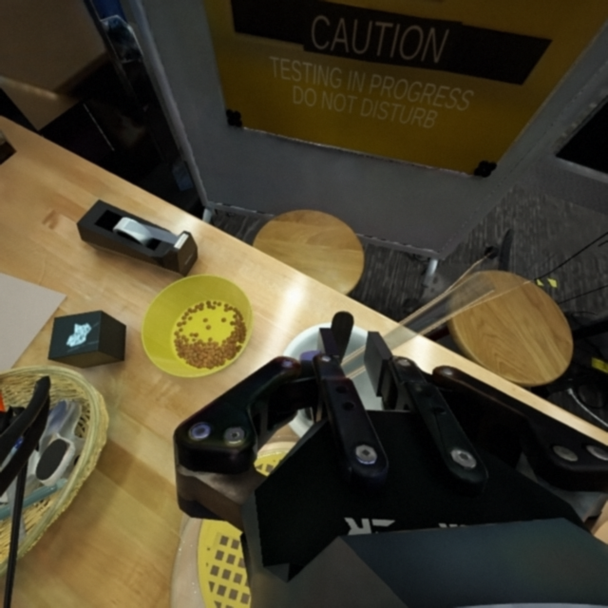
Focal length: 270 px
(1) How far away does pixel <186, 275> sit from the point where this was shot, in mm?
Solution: 373 mm
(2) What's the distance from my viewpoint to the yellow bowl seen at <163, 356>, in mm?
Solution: 304 mm
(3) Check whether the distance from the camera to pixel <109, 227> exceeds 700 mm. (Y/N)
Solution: N
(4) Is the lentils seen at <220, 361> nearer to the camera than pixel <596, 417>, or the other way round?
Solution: The lentils seen at <220, 361>
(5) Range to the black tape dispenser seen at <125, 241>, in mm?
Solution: 334 mm
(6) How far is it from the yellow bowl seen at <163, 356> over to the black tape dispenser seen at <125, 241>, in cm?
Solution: 15.3 cm
